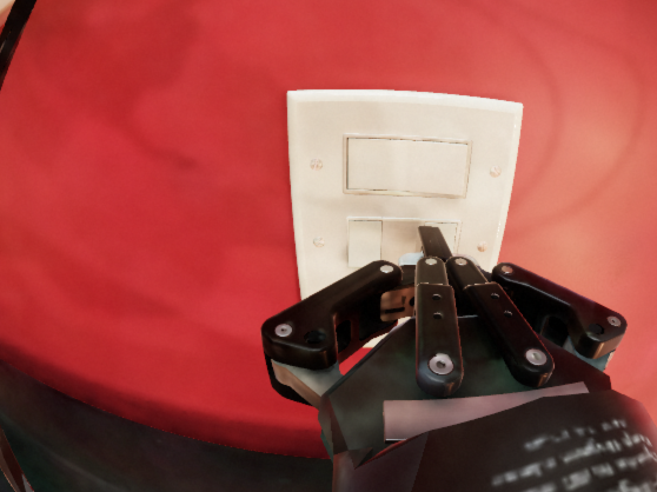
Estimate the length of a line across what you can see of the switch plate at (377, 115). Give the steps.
Real size ≈ 12.2 cm
Edges: (290, 194), (511, 194)
Size in pixels = 511 - 290 = 221 px
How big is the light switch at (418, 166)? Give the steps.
Real size ≈ 6.0 cm
Edges: (347, 162), (464, 169)
Size in pixels = √((464 - 347)² + (169 - 162)²) = 117 px
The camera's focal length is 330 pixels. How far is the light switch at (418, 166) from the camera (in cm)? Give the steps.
Depth = focal length · real size / size in pixels = 330 · 6.0 / 117 = 16.9 cm
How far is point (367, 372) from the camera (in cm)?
7.8
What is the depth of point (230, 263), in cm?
19.8
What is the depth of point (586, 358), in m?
0.086
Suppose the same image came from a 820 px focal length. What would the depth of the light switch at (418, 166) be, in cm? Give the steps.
Depth = focal length · real size / size in pixels = 820 · 6.0 / 117 = 42.1 cm
